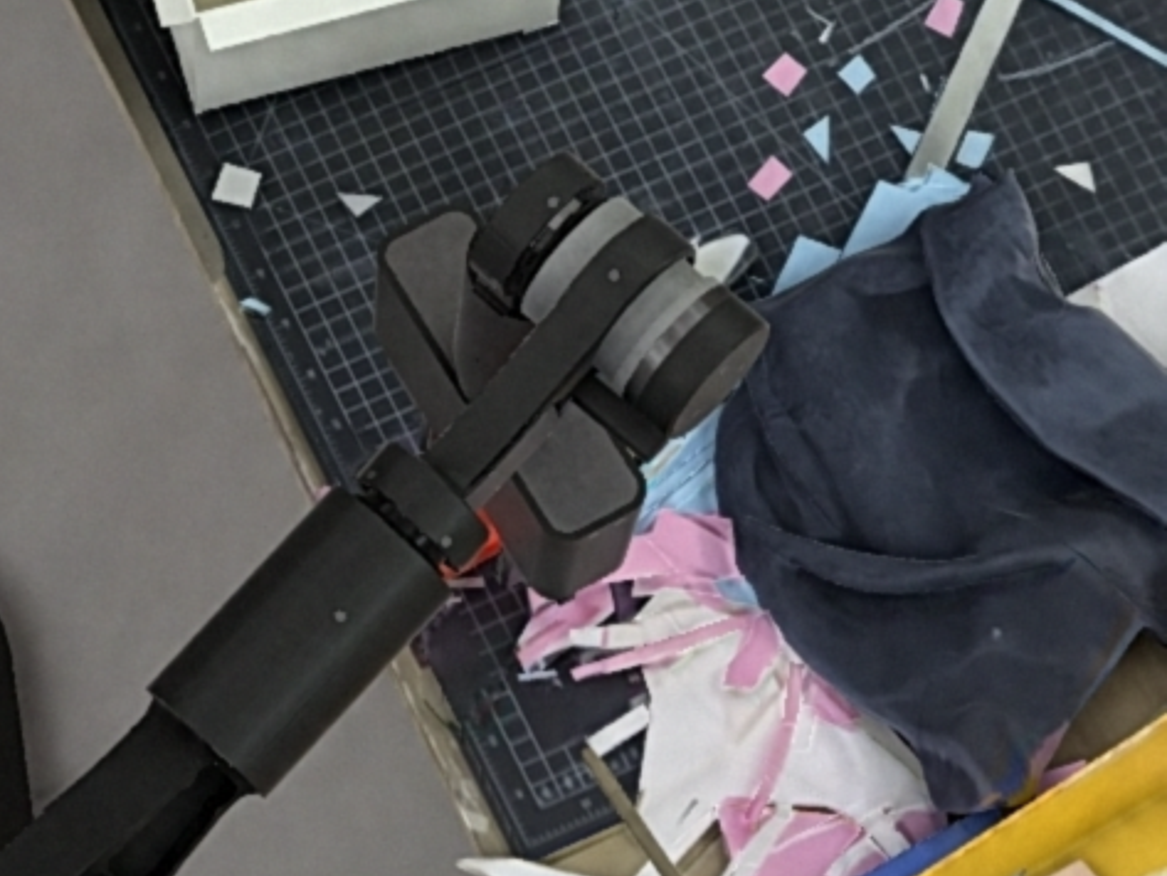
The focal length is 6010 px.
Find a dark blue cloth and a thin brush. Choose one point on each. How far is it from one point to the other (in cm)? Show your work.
Dark blue cloth: pixel (877, 504), depth ≈ 247.7 cm
Thin brush: pixel (603, 780), depth ≈ 235.3 cm
Difference in the image plane ≈ 16.3 cm
Depth difference = 247.7 − 235.3 = 12.4 cm
Straight-line distance = √(difference in the image plane² + depth difference²) = √(16.3² + 12.4²) = 20.5 cm
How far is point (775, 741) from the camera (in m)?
2.472
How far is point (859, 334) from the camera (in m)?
2.501
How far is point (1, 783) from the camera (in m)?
3.296
